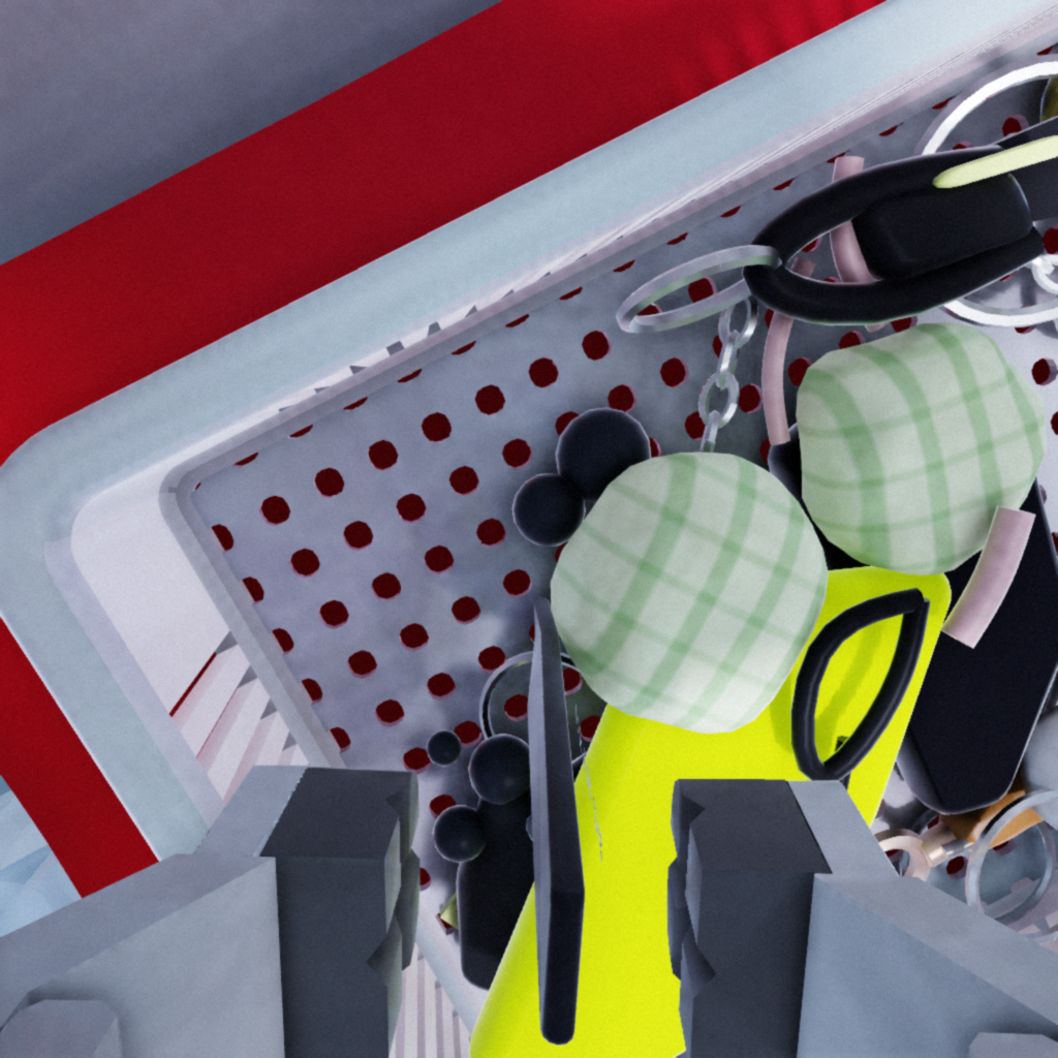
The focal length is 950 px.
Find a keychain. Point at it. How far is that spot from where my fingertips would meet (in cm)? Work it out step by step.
Where the fingertips would meet: pixel (544, 834), depth: about 9.1 cm
Keychain: pixel (923, 425), depth: about 11.7 cm
Ahead = object depth - fingertip depth = 11.7 - 9.1 = 2.6 cm
Right of the fingertips: about 4.7 cm
Down from the fingertips: about -4.2 cm
Distance = sqrt(ahead^2 + right^2 + down^2) = sqrt(2.6^2 + 4.7^2 + (-4.2)^2) = 6.8 cm
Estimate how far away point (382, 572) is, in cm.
14.8
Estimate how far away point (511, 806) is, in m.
0.14
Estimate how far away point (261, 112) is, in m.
0.18
